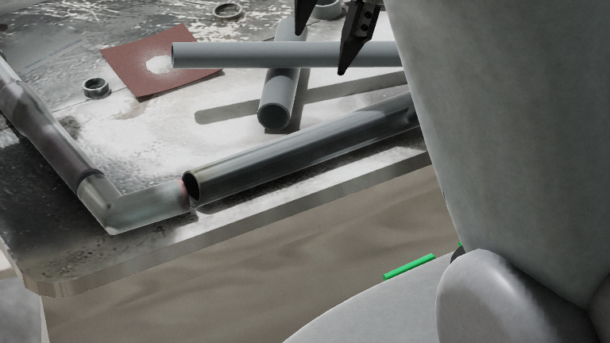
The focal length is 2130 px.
(1) What's the range from the camera to the long grey pipe at (287, 56)?
Options: 0.80 m | 1.71 m
Solution: 1.71 m
(2) What distance is there between the long grey pipe at (287, 56) and the point at (305, 13)?
Options: 0.08 m | 0.02 m | 0.04 m | 0.17 m
Solution: 0.08 m
(3) Find the depth of the small grey ring at (105, 87).
Options: 0.85 m | 0.20 m | 0.41 m | 1.77 m
Solution: 1.77 m
(4) From where this photo was taken, how far away is the brown sandpaper at (133, 64)?
Options: 1.80 m | 3.48 m
Solution: 1.80 m
(5) depth from camera for the thick grey pipe at (379, 120)
Options: 1.65 m | 0.18 m | 0.38 m | 0.79 m
Solution: 1.65 m
(6) Find the distance between the grey elbow fitting at (148, 206) and the camera.
Options: 3.64 m | 1.05 m | 2.41 m | 1.59 m
Solution: 1.59 m
(7) Depth to the point at (556, 107), please.
Options: 2.24 m | 1.14 m
Solution: 1.14 m
